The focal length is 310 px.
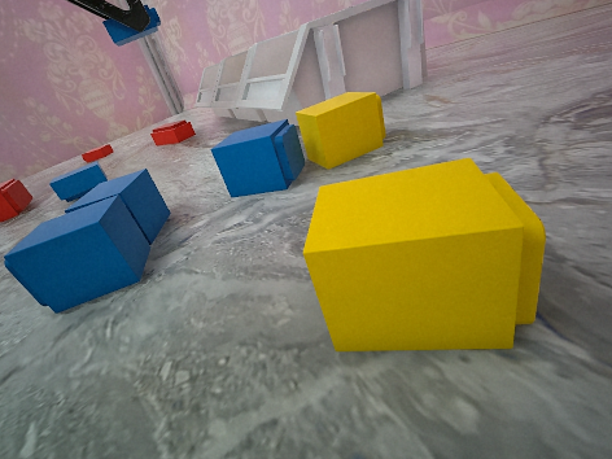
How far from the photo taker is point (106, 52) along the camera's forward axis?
787 mm

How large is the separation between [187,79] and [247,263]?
0.931m

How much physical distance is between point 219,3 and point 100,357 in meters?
0.814

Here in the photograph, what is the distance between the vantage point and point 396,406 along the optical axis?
2.61 inches

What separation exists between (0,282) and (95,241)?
4.86 inches

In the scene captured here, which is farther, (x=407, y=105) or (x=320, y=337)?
(x=407, y=105)

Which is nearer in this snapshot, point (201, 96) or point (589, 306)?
point (589, 306)

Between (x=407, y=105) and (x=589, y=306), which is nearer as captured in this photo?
(x=589, y=306)

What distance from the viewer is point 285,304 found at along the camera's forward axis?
10.1 cm

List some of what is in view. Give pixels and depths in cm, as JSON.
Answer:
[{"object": "yellow toy brick", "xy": [337, 130], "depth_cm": 18.1}, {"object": "blue toy brick", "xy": [278, 151], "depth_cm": 17.0}]

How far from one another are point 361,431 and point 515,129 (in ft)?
0.550

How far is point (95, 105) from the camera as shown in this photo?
0.778 metres

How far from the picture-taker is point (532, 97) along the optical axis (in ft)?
0.652

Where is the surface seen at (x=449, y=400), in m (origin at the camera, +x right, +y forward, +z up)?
(0.028, 0.065, -0.034)

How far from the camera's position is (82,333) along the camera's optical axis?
0.377ft

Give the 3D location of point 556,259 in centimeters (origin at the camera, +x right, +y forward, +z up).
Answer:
(6.7, 8.9, -0.8)

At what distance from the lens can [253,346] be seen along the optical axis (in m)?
0.089

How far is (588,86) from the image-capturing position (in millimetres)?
190
